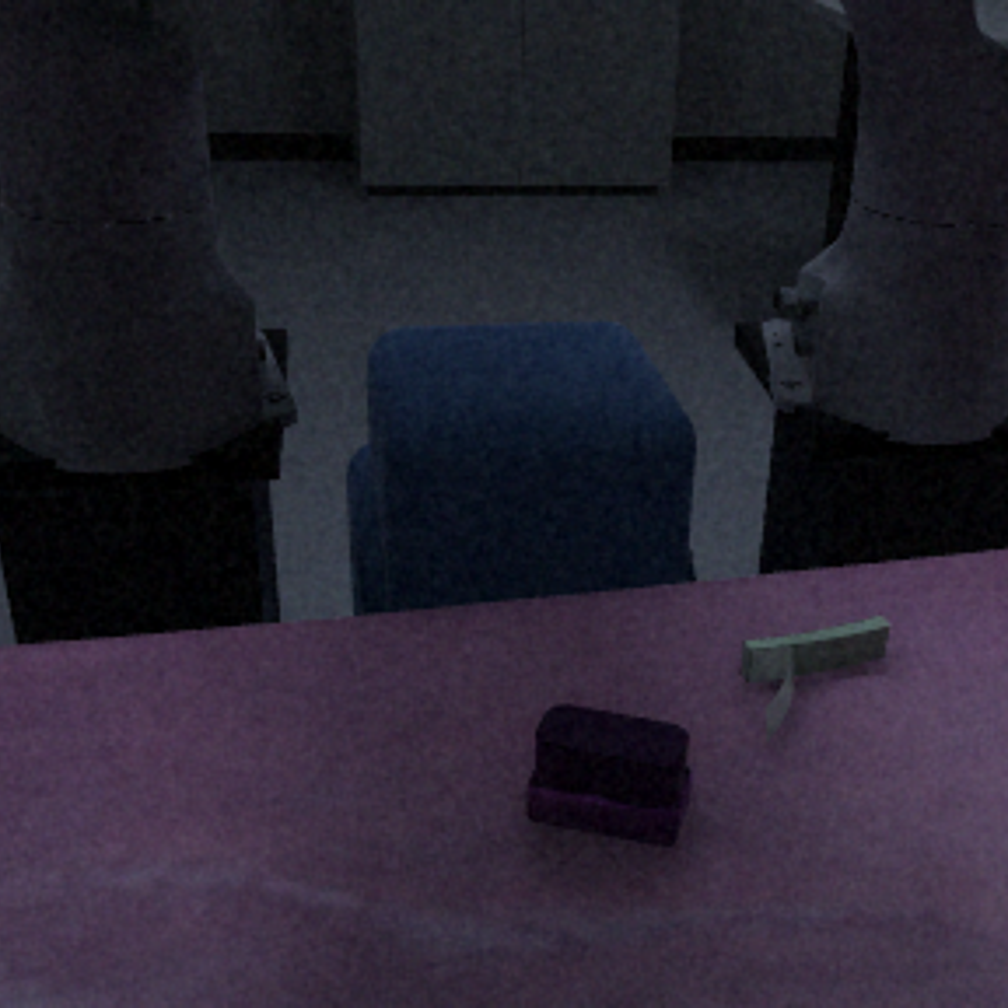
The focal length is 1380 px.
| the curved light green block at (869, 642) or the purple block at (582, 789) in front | The purple block. |
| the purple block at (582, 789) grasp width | 6 cm. |
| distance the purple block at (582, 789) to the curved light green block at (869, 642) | 19 cm. |
